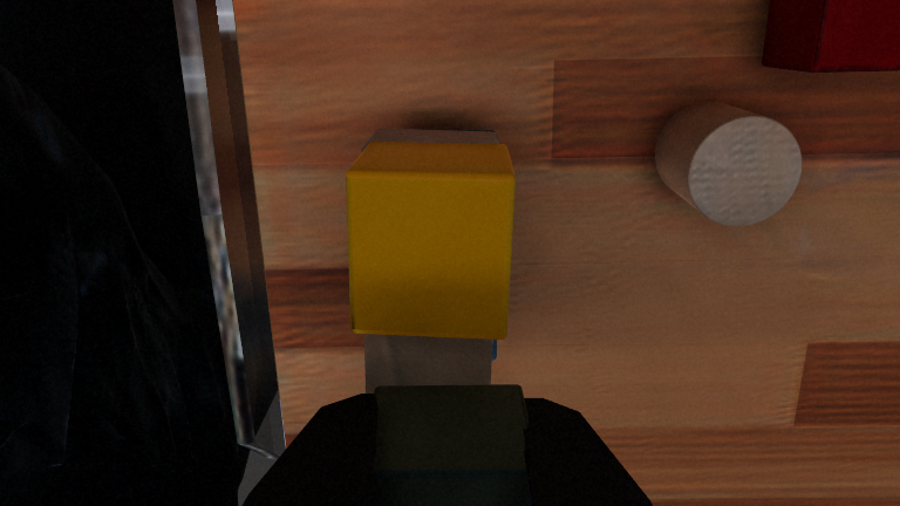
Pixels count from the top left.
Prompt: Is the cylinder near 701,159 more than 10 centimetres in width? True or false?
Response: False.

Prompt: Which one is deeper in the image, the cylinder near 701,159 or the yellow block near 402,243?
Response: cylinder

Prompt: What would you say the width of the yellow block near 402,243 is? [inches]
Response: 1.1

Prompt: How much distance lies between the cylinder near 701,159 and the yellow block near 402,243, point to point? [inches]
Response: 3.5

